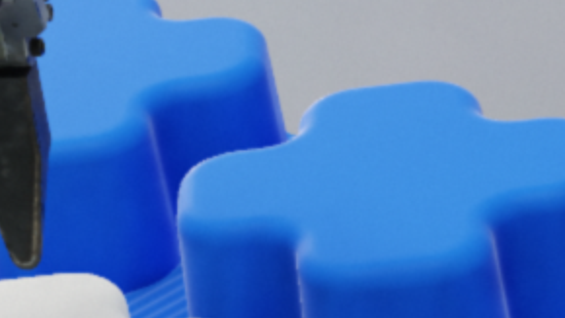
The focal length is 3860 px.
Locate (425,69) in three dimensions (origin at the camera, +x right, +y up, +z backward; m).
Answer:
(0.077, 0.048, -2.073)

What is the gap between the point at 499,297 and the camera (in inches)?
44.63

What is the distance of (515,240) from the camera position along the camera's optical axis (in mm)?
1149

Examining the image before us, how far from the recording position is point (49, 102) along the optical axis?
1.253 metres

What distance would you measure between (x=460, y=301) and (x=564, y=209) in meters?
0.049

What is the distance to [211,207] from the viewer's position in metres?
1.167

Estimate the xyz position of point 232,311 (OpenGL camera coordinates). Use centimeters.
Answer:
(-1.5, -4.6, -116.5)

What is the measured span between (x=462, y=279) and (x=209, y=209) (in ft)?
0.296

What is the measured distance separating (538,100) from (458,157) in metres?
0.849

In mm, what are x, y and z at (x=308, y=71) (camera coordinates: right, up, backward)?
(14, 47, -2091)

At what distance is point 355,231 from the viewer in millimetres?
1140

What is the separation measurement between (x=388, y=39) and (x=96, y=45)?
83.3cm

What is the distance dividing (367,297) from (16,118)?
0.403ft

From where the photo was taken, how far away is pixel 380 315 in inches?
44.14

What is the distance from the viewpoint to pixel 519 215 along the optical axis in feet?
3.763

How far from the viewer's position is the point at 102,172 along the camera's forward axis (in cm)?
122.4

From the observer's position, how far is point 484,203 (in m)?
1.145

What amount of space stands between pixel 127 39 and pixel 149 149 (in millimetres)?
67
